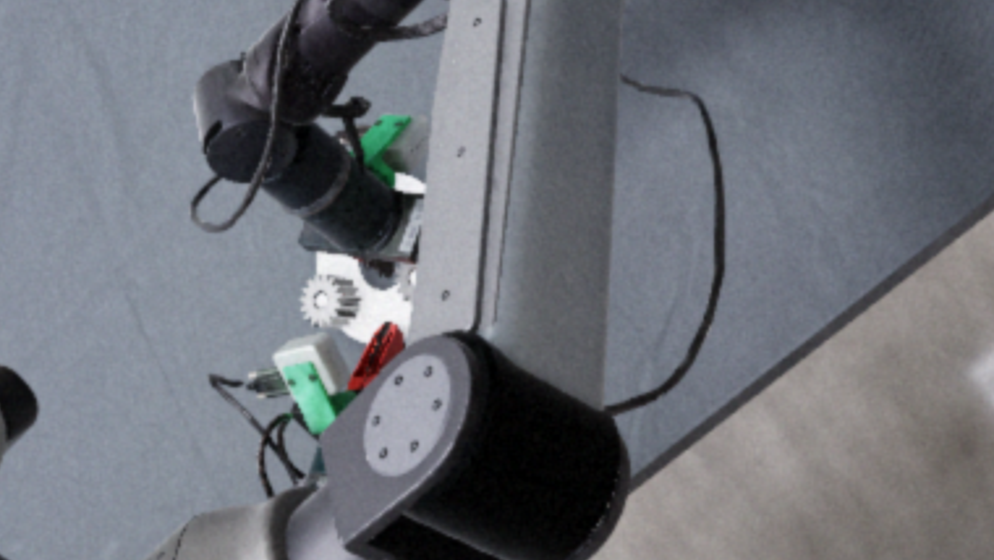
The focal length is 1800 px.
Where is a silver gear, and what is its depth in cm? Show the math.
Location: (336, 297)
Endpoints: (330, 274), (330, 326)
Size in pixels = 326 − 274 = 52 px
Physical size ≈ 4.1 cm
Depth = focal length × physical size ÷ size in pixels = 1800 × 4.1 ÷ 52 = 141.9 cm
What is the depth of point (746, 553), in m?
2.203
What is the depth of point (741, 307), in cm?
126.6
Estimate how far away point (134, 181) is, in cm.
160.9
